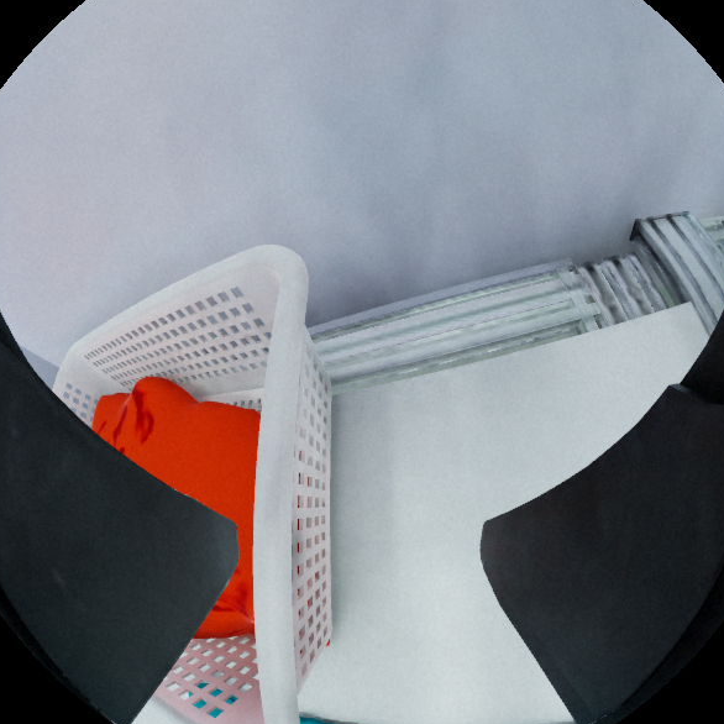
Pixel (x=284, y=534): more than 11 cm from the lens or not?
no
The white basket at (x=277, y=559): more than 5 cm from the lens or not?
yes
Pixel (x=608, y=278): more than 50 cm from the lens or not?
no
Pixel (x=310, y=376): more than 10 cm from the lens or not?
yes
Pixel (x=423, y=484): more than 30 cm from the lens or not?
no
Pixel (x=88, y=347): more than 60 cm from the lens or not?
no
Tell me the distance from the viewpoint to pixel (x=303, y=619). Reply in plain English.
Around 10.7 cm.
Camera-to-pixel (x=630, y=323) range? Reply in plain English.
Roughly 16.0 cm.
